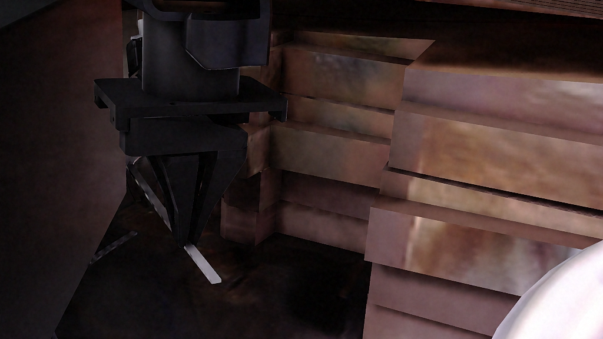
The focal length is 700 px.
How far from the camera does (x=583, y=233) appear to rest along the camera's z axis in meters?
0.452

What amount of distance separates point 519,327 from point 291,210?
583mm

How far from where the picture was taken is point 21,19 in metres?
0.377

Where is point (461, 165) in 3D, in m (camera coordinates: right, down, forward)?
(0.108, -0.003, 0.470)

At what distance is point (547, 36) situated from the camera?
597mm

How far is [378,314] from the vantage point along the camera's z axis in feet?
1.752

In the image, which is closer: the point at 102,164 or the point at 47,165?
the point at 47,165

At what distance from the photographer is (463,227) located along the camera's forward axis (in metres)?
0.456

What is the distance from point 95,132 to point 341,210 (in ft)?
0.788

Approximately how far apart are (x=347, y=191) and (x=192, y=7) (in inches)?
12.02

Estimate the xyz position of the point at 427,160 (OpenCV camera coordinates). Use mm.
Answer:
(86, -6, 478)

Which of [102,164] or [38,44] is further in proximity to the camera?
[102,164]

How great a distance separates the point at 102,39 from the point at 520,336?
0.497m

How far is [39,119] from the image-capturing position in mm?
411

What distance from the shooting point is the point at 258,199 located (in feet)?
2.129

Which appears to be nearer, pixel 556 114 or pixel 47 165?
pixel 47 165

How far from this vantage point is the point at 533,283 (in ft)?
1.478
